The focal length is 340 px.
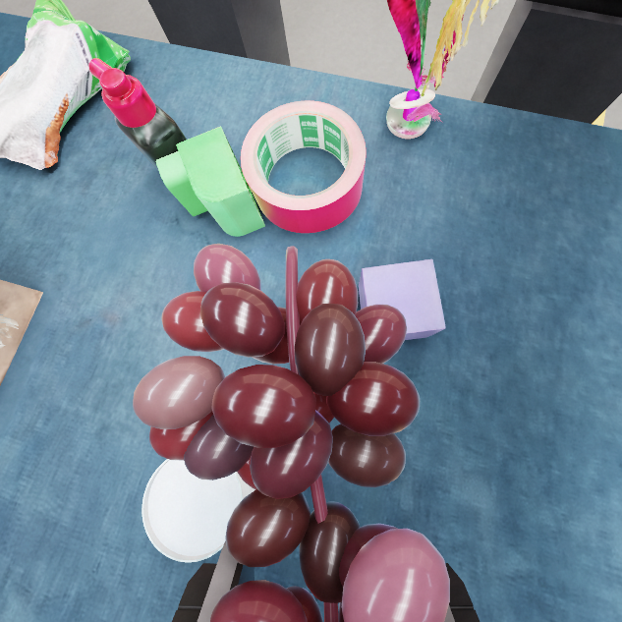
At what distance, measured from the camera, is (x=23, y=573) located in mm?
269

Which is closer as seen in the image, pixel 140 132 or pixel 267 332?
pixel 267 332

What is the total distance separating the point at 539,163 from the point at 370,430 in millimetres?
334

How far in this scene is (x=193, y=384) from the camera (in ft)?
0.262

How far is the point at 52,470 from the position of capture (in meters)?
0.282

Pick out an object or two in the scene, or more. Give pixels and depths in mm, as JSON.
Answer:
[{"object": "red tape roll", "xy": [350, 149], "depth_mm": 265}]

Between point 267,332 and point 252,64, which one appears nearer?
point 267,332

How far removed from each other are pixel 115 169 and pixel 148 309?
0.149 m

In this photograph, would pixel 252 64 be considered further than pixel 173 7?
No

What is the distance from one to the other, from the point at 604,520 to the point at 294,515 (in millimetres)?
278

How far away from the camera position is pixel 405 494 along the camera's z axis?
0.254 metres

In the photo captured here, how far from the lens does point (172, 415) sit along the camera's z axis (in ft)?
0.260

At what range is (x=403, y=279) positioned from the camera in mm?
236

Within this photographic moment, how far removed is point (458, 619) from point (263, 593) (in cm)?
4.4

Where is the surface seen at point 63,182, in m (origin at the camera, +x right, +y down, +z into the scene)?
(-0.241, -0.129, 0.335)

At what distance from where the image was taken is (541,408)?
0.257 metres

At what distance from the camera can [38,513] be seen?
10.88 inches

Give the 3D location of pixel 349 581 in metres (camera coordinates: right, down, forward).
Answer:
(0.007, 0.048, 0.063)
